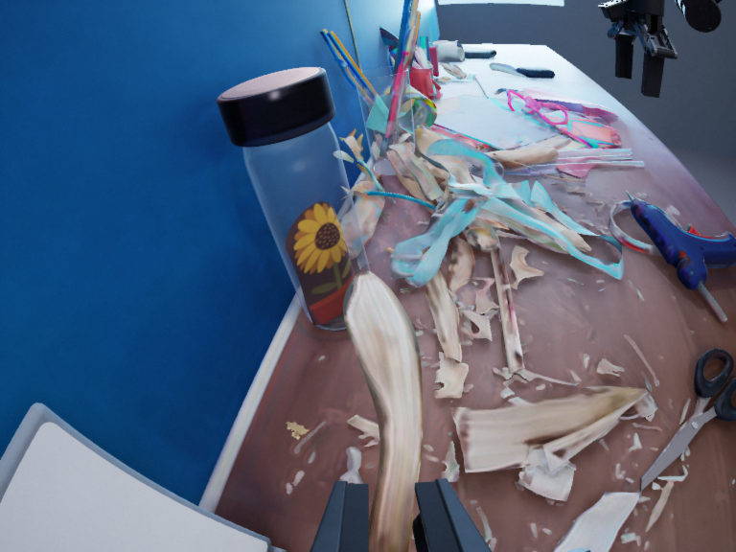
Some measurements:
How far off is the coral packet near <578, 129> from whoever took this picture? 50.8 centimeters
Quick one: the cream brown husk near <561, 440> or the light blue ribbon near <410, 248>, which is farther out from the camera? the light blue ribbon
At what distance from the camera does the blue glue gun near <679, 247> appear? 25.8 centimeters
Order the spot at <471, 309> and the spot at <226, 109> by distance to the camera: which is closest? the spot at <226, 109>
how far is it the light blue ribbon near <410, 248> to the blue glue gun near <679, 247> 25.9 centimeters
